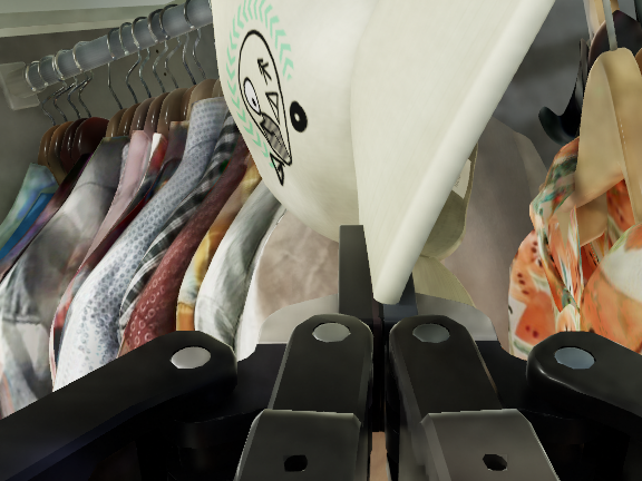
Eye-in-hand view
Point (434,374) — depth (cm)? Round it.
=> Approximately 9 cm.
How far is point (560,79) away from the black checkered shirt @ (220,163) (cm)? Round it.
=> Straight line: 44 cm.
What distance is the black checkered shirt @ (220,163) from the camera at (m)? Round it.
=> It's 0.57 m away.
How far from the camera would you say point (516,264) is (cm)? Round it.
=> Estimated at 53 cm.
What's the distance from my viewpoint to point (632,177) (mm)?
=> It's about 250 mm away.
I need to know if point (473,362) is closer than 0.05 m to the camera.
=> No.
